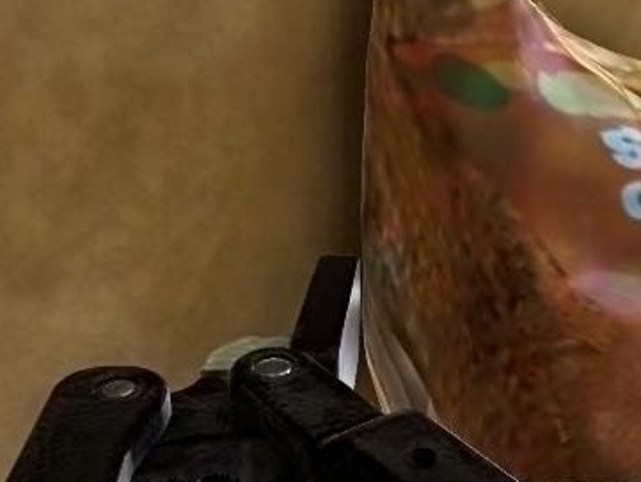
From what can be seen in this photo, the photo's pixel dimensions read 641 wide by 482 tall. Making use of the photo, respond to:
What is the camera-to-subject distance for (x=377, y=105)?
162 millimetres

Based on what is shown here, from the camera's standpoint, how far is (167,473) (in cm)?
11.1

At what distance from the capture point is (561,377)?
0.129 metres

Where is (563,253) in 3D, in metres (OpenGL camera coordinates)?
(0.038, -0.002, -0.135)

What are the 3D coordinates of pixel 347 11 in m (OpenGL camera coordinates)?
(0.006, 0.042, -0.168)

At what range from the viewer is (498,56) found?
14.5 cm

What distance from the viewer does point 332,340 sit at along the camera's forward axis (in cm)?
12.6

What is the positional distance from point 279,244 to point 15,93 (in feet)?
0.184

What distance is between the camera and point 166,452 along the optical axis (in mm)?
109

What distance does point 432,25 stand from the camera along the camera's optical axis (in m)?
0.148

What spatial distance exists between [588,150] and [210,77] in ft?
0.213

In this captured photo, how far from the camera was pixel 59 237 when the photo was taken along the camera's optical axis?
15.0cm

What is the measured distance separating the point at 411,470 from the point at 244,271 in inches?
3.53
